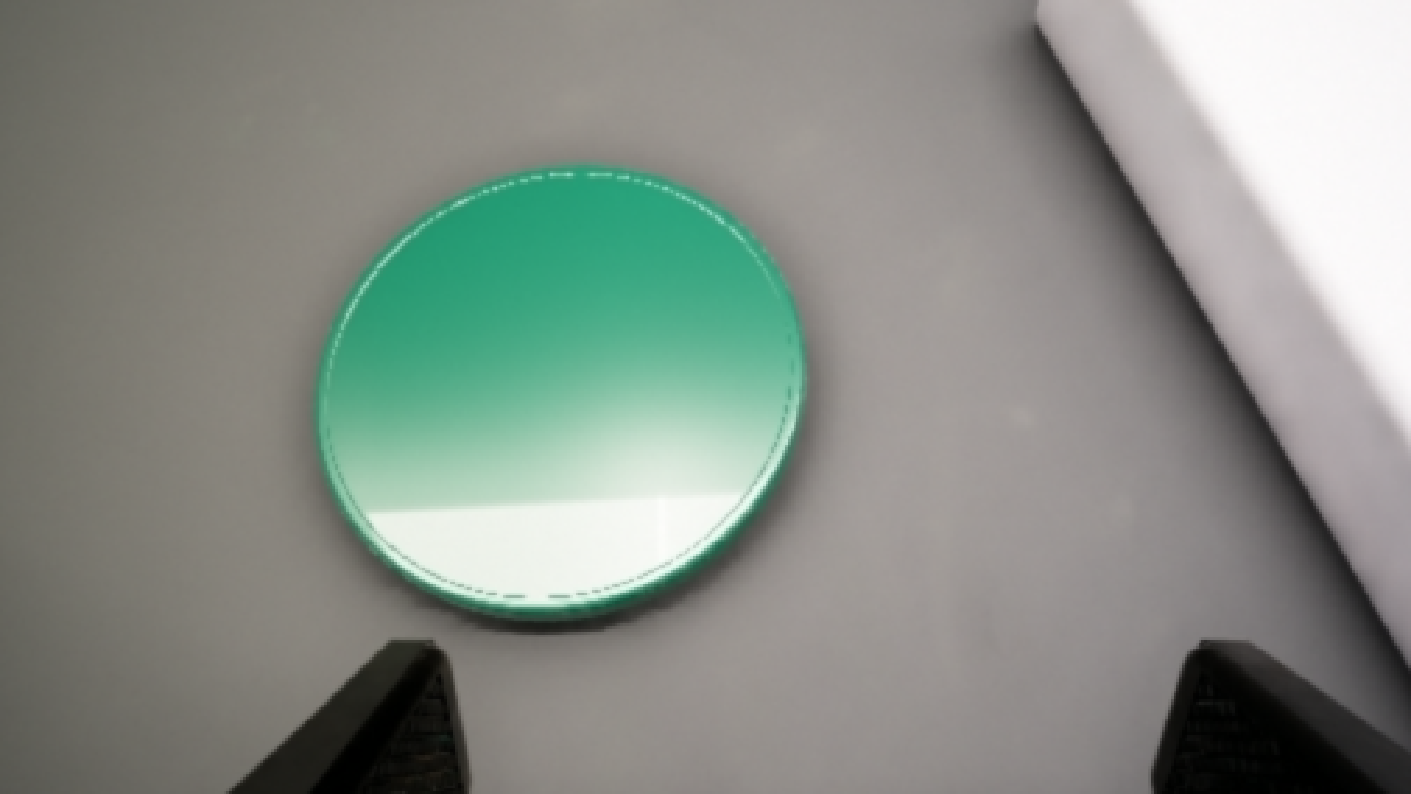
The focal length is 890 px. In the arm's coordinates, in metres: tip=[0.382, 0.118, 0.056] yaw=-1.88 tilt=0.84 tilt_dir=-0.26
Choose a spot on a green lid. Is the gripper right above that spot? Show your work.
Green lid: pixel (557, 482)
Where the gripper would land: (804, 737)
Gap right in the picture ≈ -0.040 m
Gap up in the picture ≈ 0.040 m
Picture right, in the arm's axes = (cos(yaw), sin(yaw)) = (cos(-1.88), sin(-1.88)) = (-0.304, -0.953)
Picture up, in the arm's axes = (-sin(yaw), cos(yaw)) = (0.953, -0.304)
Move = gap right × picture right + gap up × picture up = -0.040 × (-0.304, -0.953) + 0.040 × (0.953, -0.304) = (0.050, 0.026) m
Target = tip + move = (0.382, 0.118) + (0.050, 0.026) = (0.432, 0.144) m
Length of the move = √(0.050² + 0.026²) = 0.056 m
Lined up (within 0.02 m)? 0.056 ≥ 0.02, so no
